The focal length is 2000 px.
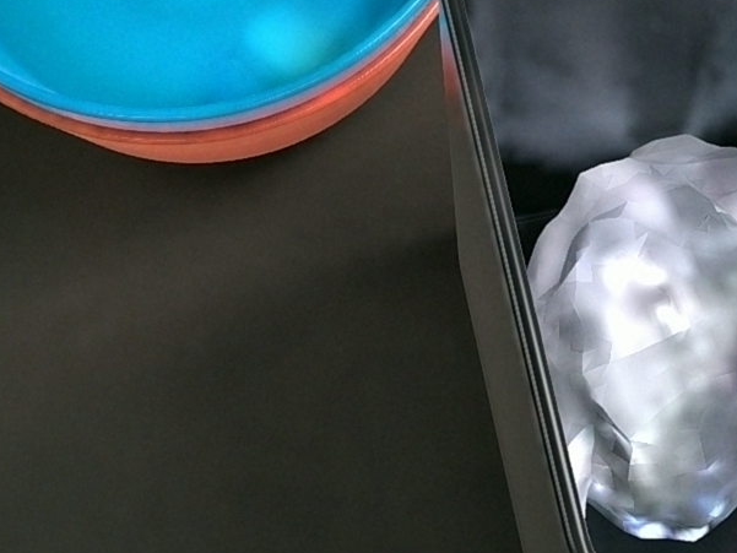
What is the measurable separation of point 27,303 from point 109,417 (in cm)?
2.9

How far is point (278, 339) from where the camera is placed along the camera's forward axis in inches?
15.52

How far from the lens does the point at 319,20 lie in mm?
397

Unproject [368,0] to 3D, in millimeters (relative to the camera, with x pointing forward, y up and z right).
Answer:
(397, 55, 0)

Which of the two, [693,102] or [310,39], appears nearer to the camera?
[693,102]

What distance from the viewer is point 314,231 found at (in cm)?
40.0

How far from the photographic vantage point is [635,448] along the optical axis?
1.127 ft

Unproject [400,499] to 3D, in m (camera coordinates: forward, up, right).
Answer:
(0.384, -0.043, 0.006)

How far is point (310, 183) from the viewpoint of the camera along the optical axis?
1.324 ft

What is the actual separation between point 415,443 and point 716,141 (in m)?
0.081

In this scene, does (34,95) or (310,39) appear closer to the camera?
(34,95)

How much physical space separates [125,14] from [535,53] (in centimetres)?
11.0

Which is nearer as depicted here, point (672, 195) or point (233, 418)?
point (672, 195)

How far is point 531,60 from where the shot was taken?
0.323 m

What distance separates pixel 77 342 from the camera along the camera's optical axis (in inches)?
15.59

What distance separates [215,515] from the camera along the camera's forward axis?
0.385 metres

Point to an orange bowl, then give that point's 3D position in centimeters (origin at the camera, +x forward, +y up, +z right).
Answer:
[305,123], at (36.9, 2.8, -1.2)

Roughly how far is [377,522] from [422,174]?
7.1cm
